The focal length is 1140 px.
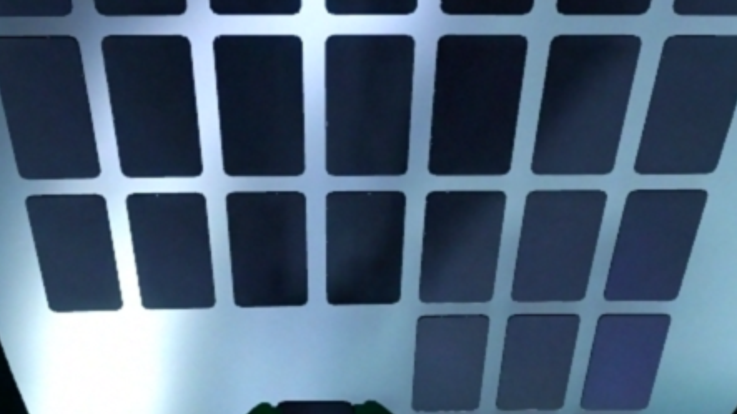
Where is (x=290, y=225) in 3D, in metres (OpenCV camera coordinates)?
(-0.008, 0.002, 0.123)

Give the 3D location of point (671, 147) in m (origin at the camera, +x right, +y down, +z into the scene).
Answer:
(0.030, -0.006, 0.117)

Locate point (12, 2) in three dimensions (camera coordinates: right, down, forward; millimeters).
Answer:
(-33, -19, 102)

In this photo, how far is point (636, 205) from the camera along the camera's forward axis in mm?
123

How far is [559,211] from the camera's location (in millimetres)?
123

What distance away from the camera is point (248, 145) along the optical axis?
0.115m

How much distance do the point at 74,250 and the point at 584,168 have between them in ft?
0.181

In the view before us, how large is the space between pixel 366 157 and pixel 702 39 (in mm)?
34

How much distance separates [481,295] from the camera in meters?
0.132

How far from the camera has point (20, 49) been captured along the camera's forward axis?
4.15 inches

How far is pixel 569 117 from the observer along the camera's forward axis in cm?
11.4

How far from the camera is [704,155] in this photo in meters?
0.118

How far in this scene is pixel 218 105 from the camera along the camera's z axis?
11.1 centimetres

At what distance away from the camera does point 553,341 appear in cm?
13.8

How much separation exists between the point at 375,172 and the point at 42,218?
1.41 inches
